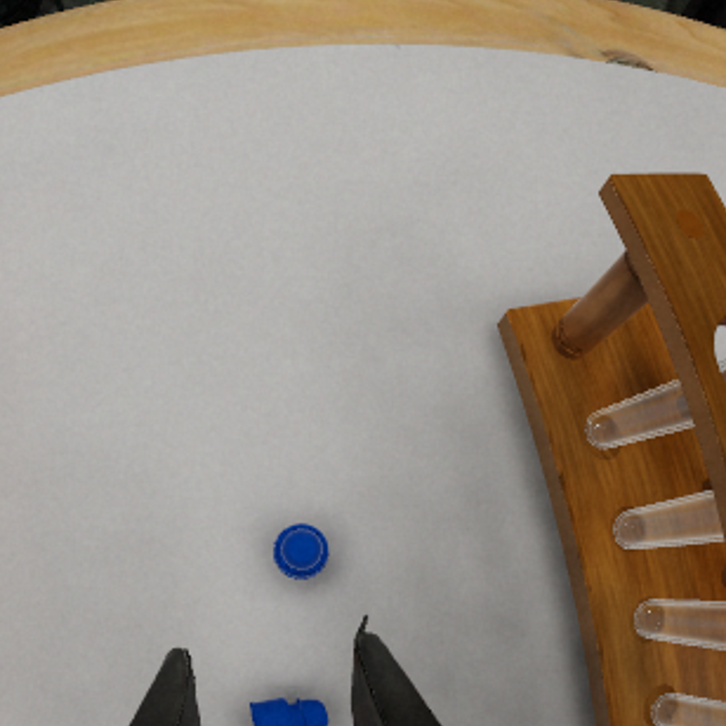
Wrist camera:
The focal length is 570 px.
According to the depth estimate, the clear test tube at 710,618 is 4.6 in from the camera.
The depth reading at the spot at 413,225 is 8.1 in.
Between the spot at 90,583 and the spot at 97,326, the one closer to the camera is the spot at 90,583.
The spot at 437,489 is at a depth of 6.8 in.
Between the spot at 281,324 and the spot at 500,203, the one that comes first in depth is the spot at 281,324.
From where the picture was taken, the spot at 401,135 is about 8.7 in away.
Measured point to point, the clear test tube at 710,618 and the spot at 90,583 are 6.8 in apart.
